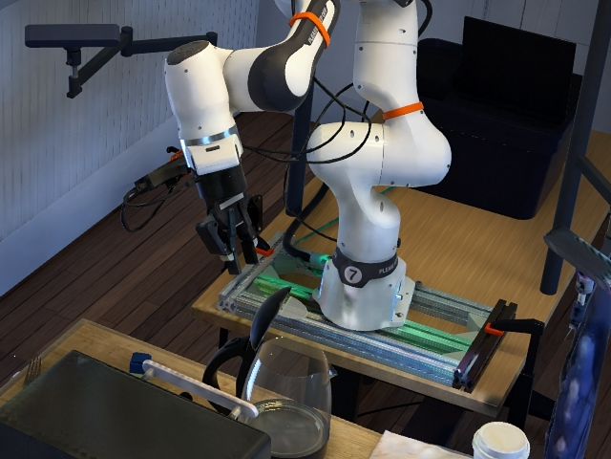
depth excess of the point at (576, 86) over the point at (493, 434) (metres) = 0.95
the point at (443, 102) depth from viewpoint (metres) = 3.14
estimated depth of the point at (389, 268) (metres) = 2.70
